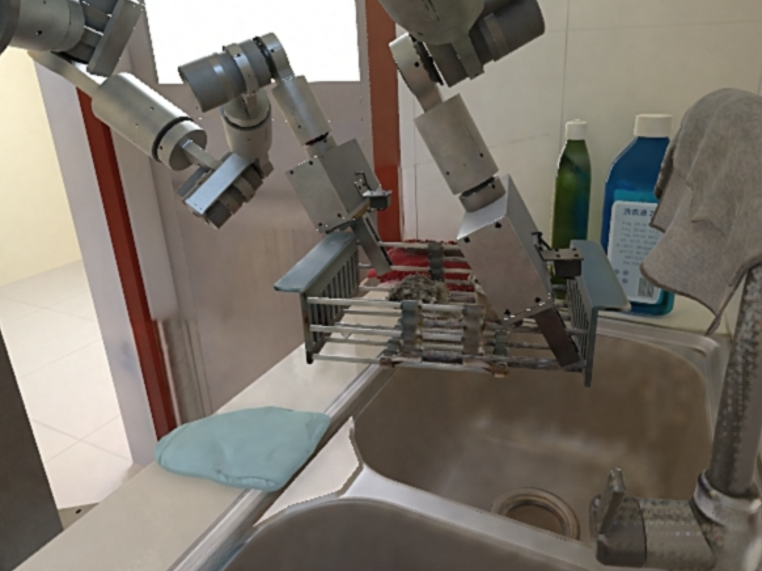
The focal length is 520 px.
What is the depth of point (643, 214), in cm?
69.5
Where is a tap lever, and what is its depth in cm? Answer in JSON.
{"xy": [609, 527], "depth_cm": 31.9}
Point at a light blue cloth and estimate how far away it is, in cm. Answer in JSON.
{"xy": [257, 434], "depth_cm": 48.5}
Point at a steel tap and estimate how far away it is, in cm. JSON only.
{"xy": [695, 531], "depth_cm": 32.1}
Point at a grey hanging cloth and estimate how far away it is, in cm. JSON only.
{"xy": [711, 231], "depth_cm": 30.9}
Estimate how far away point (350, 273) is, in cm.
68.2
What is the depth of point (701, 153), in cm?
31.9
